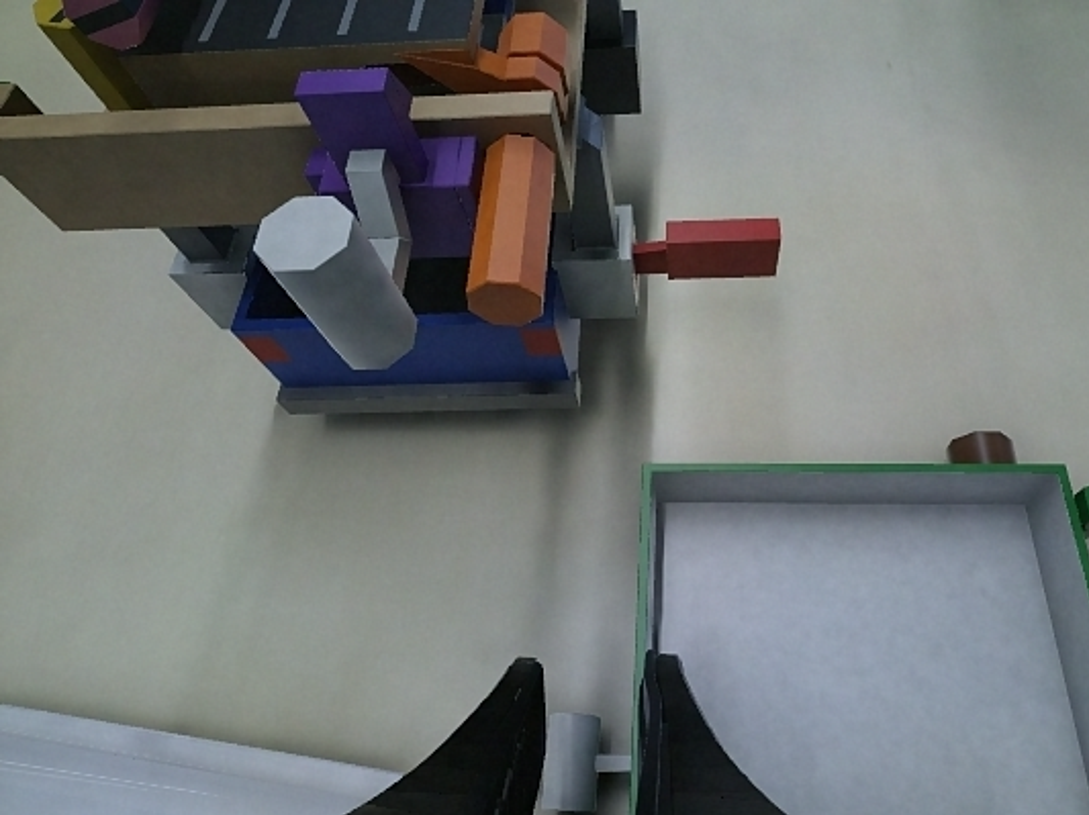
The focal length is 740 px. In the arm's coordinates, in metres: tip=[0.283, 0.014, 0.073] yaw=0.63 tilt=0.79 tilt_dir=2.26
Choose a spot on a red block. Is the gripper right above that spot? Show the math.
Red block: at (679, 256)
Going straight down, the gripper lands at: (622, 731)
Gap right in the image ≈ 0.020 m
Gap up in the image ≈ 0.131 m
Image right, in the arm's axes = (cos(yaw), sin(yaw)) = (cos(0.63), sin(0.63)) = (0.808, 0.589)
Image up, in the arm's axes = (-sin(yaw), cos(yaw)) = (-0.589, 0.808)
Move = gap right × image right + gap up × image up = 0.020 × (0.808, 0.589) + 0.131 × (-0.589, 0.808) = (-0.061, 0.118) m
Goal = tip + move = (0.283, 0.014) + (-0.061, 0.118) = (0.222, 0.132) m
Distance to move = √((-0.061)² + 0.118²) = 0.133 m
Lined up (within 0.02 m)? 0.133 ≥ 0.02, so no
